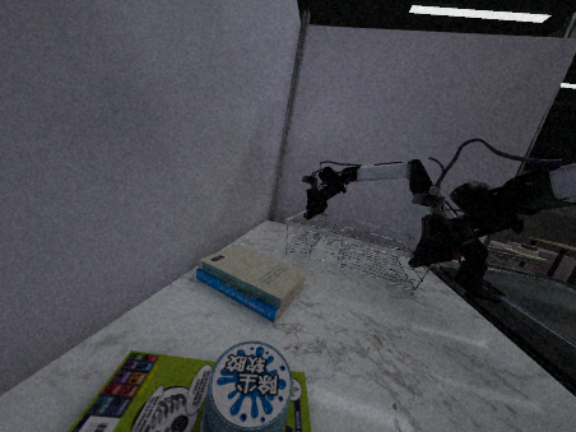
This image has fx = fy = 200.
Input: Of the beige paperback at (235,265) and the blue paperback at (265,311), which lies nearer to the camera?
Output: the blue paperback
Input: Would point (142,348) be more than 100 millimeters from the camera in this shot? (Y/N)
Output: Y
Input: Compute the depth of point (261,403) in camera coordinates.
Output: roughly 130 millimeters
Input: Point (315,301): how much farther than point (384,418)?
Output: roughly 193 millimeters
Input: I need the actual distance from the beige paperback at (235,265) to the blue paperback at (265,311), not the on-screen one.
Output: roughly 122 millimeters
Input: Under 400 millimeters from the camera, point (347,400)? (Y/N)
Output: Y
